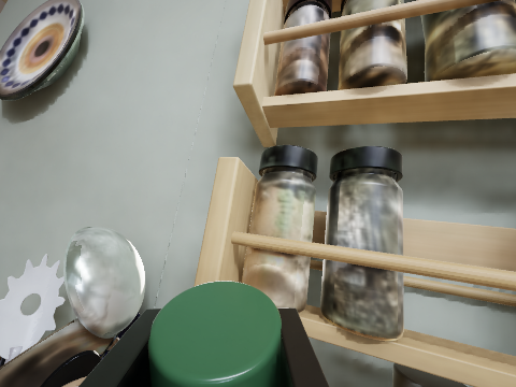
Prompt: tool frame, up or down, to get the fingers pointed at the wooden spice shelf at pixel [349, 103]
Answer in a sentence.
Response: In the gripper's own frame, pointing straight at the wooden spice shelf at pixel [349, 103] requires the gripper to move up.

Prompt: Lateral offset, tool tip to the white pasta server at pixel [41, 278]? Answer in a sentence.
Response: The arm's lateral step to align the jaws with the white pasta server at pixel [41, 278] is 0.220m left.

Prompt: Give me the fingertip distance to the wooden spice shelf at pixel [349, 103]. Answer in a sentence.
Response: The wooden spice shelf at pixel [349, 103] sits 0.168m from the gripper's fingertips.

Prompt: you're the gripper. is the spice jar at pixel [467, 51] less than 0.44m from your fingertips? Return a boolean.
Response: True

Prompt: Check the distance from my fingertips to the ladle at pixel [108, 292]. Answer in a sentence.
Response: The distance separating the ladle at pixel [108, 292] from the fingertips is 0.131m.

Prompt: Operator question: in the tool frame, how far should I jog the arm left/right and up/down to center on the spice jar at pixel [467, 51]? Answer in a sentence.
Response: The sideways and vertical offset from the gripper's axis to the spice jar at pixel [467, 51] is 0.141m right and 0.131m up.

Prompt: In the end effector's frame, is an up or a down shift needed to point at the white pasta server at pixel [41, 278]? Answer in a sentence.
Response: In the gripper's frame, the vertical direction toward the white pasta server at pixel [41, 278] is down.

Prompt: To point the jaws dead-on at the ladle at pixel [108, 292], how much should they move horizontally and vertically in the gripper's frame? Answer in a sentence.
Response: In the end effector's frame, pointing the fingers straight at the ladle at pixel [108, 292] calls for a shift of 0.094m left and 0.029m down.

